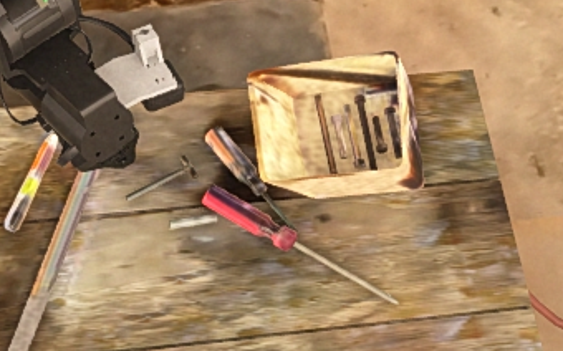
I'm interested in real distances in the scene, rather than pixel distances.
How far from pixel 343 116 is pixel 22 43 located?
1.486 ft

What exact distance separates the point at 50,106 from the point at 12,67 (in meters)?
0.046

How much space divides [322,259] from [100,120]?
0.337 metres

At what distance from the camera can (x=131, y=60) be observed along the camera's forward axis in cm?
117.0

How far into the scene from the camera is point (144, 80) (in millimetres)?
1157

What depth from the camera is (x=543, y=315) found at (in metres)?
2.158

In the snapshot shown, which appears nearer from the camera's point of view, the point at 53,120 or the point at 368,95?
the point at 53,120

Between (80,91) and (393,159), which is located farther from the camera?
(393,159)

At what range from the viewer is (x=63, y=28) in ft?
3.434

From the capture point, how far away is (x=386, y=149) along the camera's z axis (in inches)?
52.87

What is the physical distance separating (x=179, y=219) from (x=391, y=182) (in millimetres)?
228

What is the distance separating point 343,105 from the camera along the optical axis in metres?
1.371

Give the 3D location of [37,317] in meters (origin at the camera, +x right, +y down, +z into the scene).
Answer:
(-0.244, 0.142, 1.216)

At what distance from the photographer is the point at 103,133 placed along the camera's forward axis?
1045 mm

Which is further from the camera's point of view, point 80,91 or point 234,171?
point 234,171

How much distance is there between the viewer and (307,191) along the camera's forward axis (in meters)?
1.293

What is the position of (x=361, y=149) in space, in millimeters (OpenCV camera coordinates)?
(88, -28, 1348)
